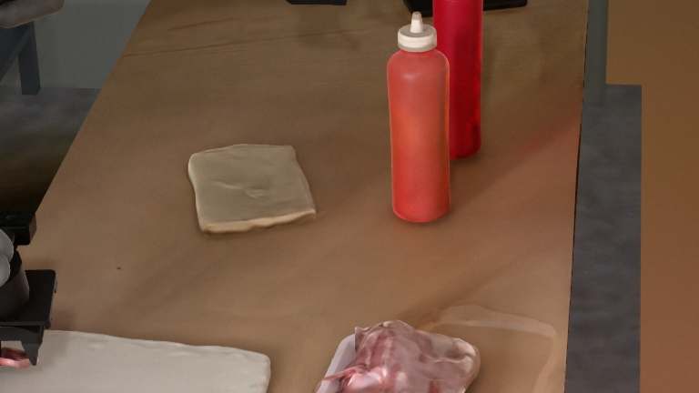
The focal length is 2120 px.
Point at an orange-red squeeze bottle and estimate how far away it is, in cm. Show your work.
Position in the image: (427, 119)
Edge pixels: (390, 134), (448, 134)
Span in pixels = 448 - 390 = 58 px
Real span: about 6.5 cm
Depth = focal length * real span / span in pixels = 2120 * 6.5 / 58 = 237.6 cm
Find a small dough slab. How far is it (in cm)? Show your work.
Position in the image: (246, 199)
Edge pixels: (195, 197), (305, 177)
Span in pixels = sqrt((305 - 195)^2 + (197 - 177)^2) = 112 px
Real span: about 13.4 cm
Depth = focal length * real span / span in pixels = 2120 * 13.4 / 112 = 253.6 cm
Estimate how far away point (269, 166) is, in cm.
251.8
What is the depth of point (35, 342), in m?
2.038
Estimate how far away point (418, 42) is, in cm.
231.6
